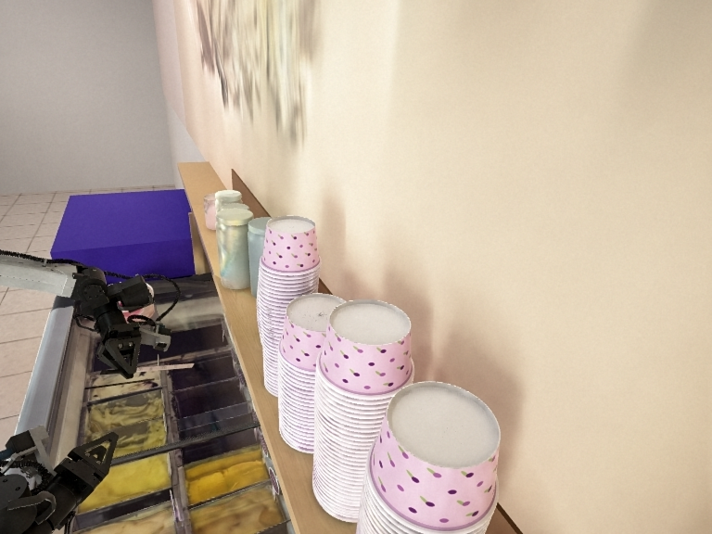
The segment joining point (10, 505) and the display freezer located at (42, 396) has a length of six hundred thirty-six millimetres.
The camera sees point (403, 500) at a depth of three hundred forty-three millimetres.
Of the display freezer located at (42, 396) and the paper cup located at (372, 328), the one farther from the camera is the display freezer.
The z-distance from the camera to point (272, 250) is six hundred forty millimetres.
